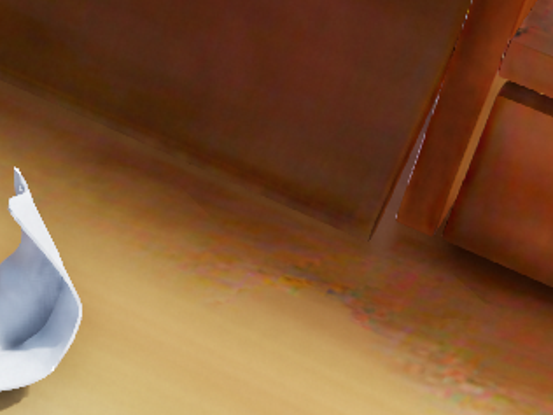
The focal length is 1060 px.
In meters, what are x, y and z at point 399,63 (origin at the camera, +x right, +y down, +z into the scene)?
(0.039, -0.045, 0.344)

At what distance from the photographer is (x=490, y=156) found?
325 mm

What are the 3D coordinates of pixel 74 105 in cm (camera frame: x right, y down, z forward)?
(-6.8, -3.4, 36.5)

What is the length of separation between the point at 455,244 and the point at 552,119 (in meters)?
0.055

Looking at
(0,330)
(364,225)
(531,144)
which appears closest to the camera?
(0,330)

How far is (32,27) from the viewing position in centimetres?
37.0

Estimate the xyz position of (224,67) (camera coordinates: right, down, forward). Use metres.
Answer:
(-0.017, -0.046, 0.355)

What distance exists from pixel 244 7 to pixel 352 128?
5.4 centimetres

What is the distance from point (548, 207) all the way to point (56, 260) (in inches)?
6.01

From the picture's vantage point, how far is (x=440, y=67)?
1.121 feet

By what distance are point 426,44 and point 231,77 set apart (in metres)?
0.064

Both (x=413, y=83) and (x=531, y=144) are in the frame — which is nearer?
(x=531, y=144)

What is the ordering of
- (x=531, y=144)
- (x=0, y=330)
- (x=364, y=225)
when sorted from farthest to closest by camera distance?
(x=364, y=225), (x=531, y=144), (x=0, y=330)

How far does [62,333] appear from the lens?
10.39 inches

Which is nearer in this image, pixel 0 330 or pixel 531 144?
pixel 0 330

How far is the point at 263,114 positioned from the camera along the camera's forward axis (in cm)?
35.1

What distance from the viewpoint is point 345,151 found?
34.4cm

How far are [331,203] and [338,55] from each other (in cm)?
4.8

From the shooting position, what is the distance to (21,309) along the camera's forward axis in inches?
10.78

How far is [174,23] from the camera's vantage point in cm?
36.1

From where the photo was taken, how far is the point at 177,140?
14.00 inches

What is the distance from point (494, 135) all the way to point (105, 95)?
13.0 centimetres
